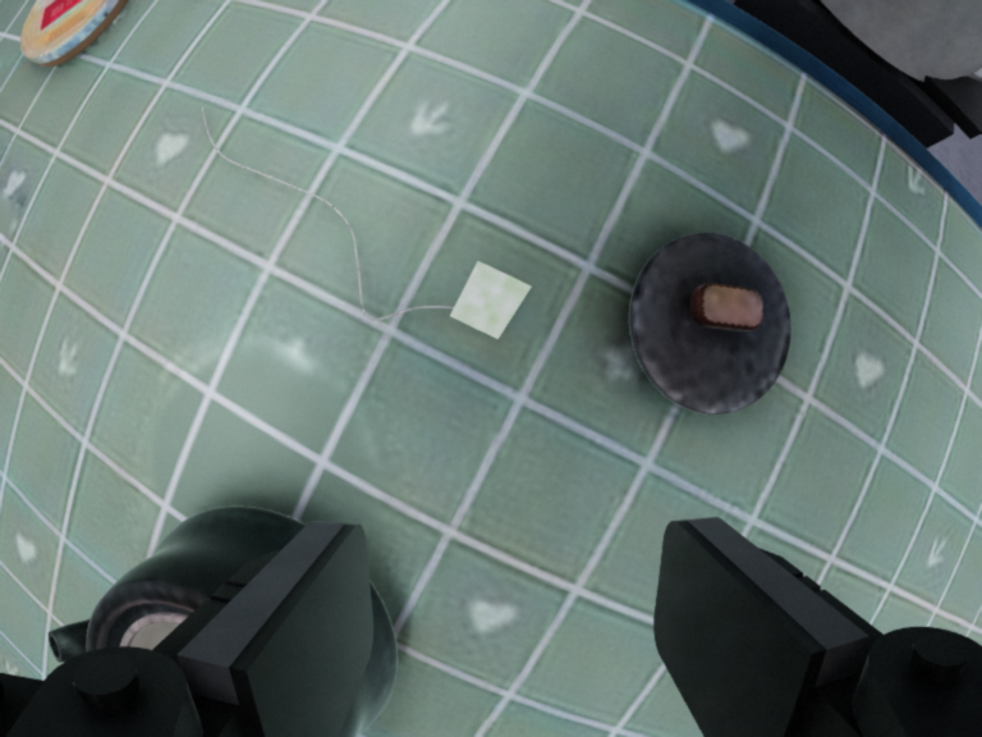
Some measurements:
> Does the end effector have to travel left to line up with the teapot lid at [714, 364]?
no
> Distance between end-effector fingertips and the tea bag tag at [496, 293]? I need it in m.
0.116 metres
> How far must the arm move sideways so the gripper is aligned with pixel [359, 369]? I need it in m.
0.047 metres left
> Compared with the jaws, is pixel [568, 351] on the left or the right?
right
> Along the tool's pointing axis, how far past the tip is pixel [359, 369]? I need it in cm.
10.3 centimetres
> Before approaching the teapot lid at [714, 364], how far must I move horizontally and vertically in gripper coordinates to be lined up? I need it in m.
0.067 metres right, 0.027 metres up
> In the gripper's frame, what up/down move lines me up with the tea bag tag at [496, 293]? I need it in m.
0.049 metres up
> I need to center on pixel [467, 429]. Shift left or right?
left
